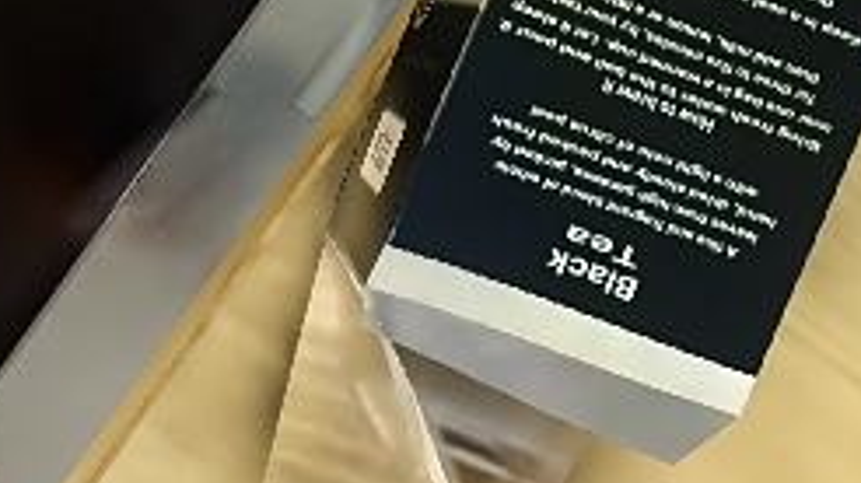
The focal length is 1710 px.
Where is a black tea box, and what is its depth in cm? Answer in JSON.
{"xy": [551, 225], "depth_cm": 28.1}
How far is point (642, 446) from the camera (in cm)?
29.8
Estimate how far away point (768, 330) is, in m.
0.289
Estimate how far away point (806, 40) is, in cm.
28.1
